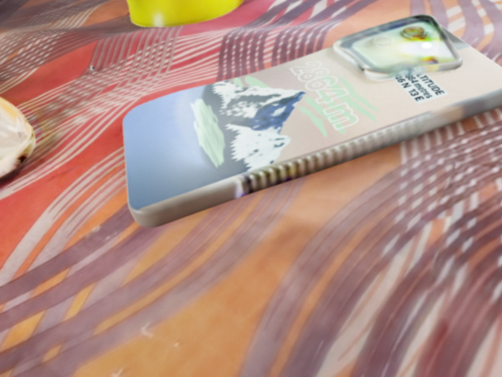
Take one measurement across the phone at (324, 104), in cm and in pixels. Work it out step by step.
Physical span: about 17.0 cm
Endpoints: (125, 173), (479, 52)
Span in pixels = sqrt((479 - 125)^2 + (173 - 52)^2) = 374 px
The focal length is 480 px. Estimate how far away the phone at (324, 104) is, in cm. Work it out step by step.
Depth = focal length * physical span / span in pixels = 480 * 17.0 / 374 = 21.8 cm
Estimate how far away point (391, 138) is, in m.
0.197
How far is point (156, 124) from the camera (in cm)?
22.3
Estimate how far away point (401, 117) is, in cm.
19.9
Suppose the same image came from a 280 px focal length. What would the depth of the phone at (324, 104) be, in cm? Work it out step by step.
Depth = focal length * physical span / span in pixels = 280 * 17.0 / 374 = 12.7 cm
